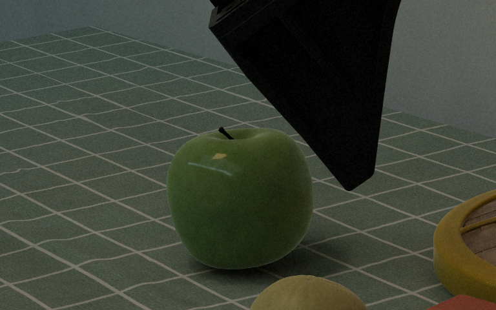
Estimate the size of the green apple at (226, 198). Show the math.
Physical size ≈ 7.7 cm
Edge pixels: (167, 198), (313, 198)
Size in the image = 313 − 167 = 146 px
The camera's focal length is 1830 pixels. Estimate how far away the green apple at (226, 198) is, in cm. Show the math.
Distance from the camera = focal length × physical size / size in the image = 1830 × 7.7 / 146 = 96.5 cm
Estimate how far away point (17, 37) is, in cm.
170.8
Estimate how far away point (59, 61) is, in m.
1.464
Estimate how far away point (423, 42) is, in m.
1.234
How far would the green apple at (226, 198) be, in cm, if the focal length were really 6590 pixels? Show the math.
Distance from the camera = focal length × physical size / size in the image = 6590 × 7.7 / 146 = 347.6 cm
